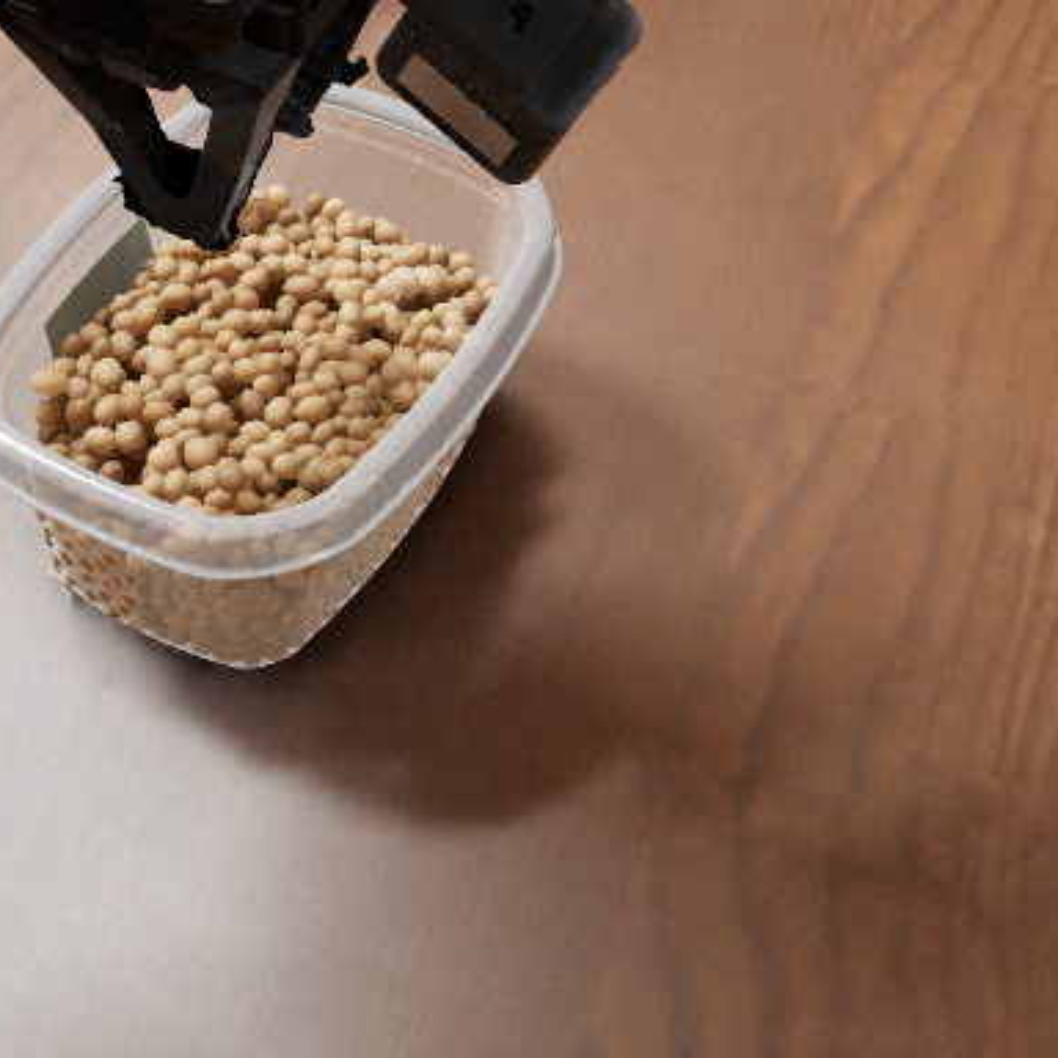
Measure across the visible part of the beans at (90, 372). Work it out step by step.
True size ≈ 4.8 cm
Edges: (37, 423), (163, 303)
Apparent size = √((163 − 37)² + (423 − 303)²) = 174 px
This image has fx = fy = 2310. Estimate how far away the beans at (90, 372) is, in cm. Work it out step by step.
Distance from the camera = focal length × true size ÷ apparent size = 2310 × 4.8 ÷ 174 = 63.7 cm
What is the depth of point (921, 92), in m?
0.768
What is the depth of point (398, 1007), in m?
0.547
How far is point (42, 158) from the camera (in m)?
0.724
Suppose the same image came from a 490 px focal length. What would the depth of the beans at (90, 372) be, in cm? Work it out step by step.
Distance from the camera = focal length × true size ÷ apparent size = 490 × 4.8 ÷ 174 = 13.5 cm
